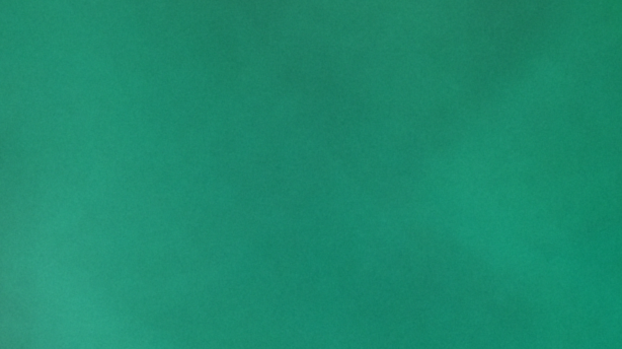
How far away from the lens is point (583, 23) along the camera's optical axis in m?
0.221

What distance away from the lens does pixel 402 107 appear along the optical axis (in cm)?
22.1

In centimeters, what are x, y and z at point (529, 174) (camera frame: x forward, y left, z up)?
(22.2, -4.7, 0.0)

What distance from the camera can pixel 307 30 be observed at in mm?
220

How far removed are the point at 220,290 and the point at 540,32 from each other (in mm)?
88

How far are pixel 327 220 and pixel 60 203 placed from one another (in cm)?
5.6

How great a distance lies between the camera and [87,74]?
0.721ft

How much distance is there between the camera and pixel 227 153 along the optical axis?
22.1 centimetres

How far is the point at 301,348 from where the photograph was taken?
0.223 metres

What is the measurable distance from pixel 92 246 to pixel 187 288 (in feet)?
0.071

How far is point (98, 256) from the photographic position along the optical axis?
0.727 ft

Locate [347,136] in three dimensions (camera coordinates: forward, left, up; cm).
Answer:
(22.1, -0.8, 0.8)

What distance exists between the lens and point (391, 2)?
22.0 centimetres

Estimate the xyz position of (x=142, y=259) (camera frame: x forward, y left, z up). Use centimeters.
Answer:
(22.2, 3.5, -1.8)

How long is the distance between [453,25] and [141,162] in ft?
0.236

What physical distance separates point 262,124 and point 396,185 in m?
0.031

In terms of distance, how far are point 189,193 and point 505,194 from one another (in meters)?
0.068

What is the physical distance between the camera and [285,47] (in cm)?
22.0
